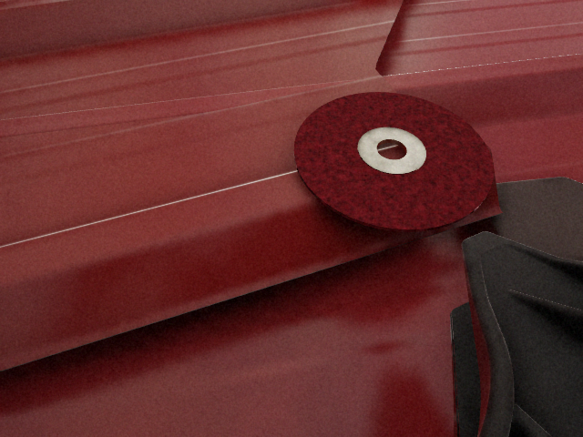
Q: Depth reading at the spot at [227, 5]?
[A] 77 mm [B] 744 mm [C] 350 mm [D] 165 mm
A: C
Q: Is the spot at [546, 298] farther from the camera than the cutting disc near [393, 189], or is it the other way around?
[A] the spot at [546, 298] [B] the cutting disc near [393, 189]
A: B
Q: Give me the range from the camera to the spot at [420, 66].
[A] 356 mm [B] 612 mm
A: A
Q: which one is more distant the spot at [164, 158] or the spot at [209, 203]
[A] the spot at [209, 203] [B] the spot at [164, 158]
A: B
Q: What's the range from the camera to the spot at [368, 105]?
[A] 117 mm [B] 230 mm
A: B
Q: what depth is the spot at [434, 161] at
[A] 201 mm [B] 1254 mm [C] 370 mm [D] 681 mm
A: A
